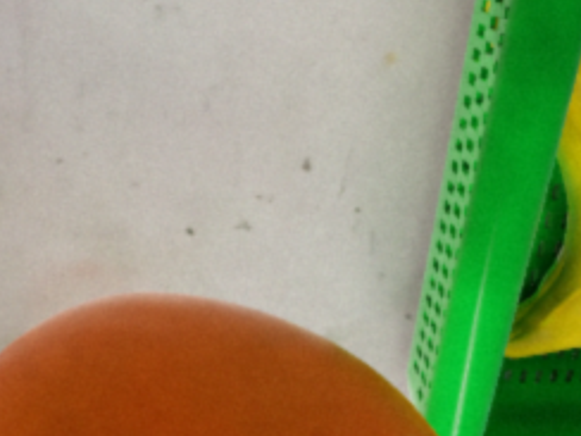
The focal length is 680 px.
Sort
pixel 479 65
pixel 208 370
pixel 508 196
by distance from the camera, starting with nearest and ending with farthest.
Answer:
pixel 208 370
pixel 508 196
pixel 479 65

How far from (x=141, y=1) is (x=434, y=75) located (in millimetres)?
103

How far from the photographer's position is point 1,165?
0.23m

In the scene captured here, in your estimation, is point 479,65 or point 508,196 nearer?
point 508,196

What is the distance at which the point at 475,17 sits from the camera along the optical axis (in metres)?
0.23

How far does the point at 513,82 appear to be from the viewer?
0.488 feet

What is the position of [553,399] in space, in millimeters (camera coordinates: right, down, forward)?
(110, 78, 310)

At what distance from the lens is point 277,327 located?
0.273 ft

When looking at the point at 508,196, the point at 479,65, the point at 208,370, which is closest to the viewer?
the point at 208,370

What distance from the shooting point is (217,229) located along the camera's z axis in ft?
0.83

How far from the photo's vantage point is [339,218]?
0.861ft

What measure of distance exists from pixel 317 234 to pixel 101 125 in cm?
9.1

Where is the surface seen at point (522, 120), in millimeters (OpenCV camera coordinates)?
(46, -20, 149)

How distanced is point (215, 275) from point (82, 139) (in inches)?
2.86

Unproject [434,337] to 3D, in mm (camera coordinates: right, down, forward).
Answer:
(48, 41, 245)

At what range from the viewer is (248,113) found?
240 millimetres

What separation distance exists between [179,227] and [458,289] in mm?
116

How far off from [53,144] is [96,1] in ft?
0.17

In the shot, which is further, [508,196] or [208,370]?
[508,196]

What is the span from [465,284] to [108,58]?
135mm

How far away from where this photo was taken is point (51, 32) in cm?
21.6

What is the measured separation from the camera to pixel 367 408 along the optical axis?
0.250 feet
